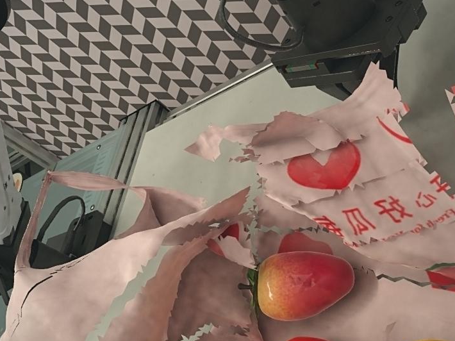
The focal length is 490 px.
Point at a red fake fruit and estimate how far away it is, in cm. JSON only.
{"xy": [282, 277], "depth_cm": 35.0}
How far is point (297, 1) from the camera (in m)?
0.327
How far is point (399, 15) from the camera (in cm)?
31.9
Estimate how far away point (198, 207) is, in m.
0.438
